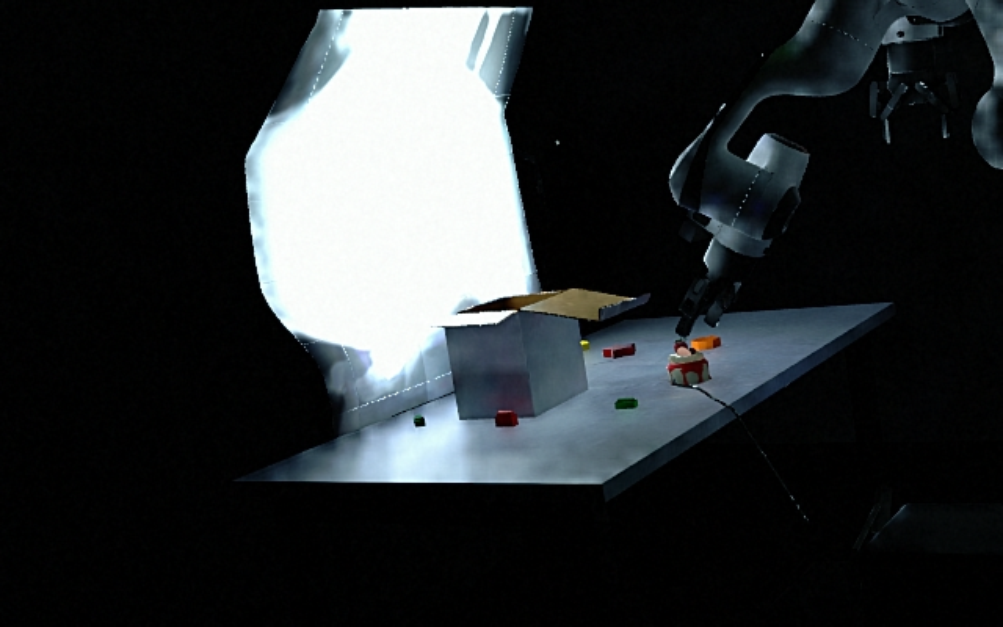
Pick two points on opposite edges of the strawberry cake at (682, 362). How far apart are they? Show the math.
Physical size ≈ 6.0 cm
Edge pixels: (667, 365), (704, 358)
Size in the image = √((704 − 667)² + (365 − 358)²) = 38 px
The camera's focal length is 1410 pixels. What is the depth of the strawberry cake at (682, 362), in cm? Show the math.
Depth = focal length × physical size / size in the image = 1410 × 6.0 / 38 = 222.6 cm
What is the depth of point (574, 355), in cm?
227.0
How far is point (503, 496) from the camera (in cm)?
178.9
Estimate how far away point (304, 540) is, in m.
2.061
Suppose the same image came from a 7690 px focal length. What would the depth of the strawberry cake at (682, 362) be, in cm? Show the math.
Depth = focal length × physical size / size in the image = 7690 × 6.0 / 38 = 1214.2 cm
